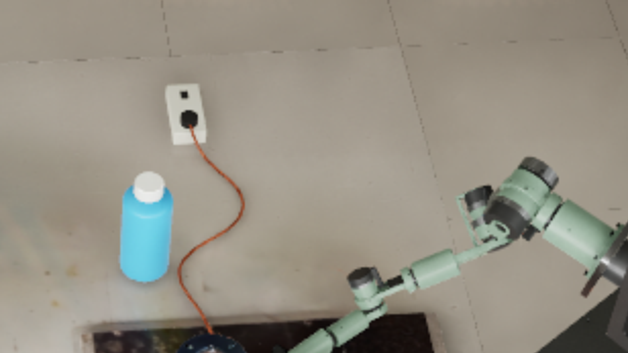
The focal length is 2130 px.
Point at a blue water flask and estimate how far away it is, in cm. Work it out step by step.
Pixel: (145, 243)
Opposite edges: (120, 231), (171, 234)
Size in the image = √((171 − 120)² + (234 − 231)²) = 51 px
Real size ≈ 11.3 cm
Distance from the camera = focal length × real size / size in the image = 2130 × 11.3 / 51 = 471.9 cm
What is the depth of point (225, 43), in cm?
547.9
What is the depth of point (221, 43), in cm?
547.7
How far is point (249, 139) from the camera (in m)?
5.257
